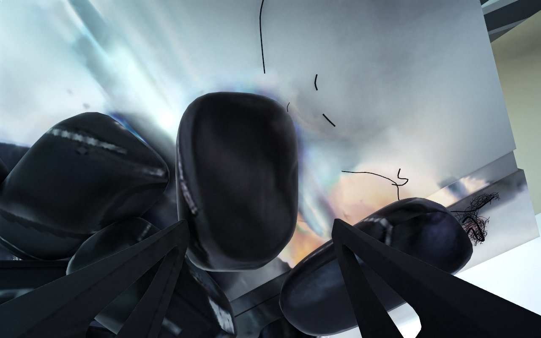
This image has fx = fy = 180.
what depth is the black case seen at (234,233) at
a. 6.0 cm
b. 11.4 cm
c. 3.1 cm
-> b
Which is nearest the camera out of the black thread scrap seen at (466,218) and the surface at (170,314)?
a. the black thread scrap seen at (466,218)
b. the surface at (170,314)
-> b
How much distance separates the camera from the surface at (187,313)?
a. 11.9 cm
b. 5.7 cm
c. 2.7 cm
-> a
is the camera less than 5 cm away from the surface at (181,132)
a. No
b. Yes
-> a
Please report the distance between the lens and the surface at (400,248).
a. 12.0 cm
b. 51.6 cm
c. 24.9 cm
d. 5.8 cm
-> a
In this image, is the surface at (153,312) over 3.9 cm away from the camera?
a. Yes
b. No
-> a
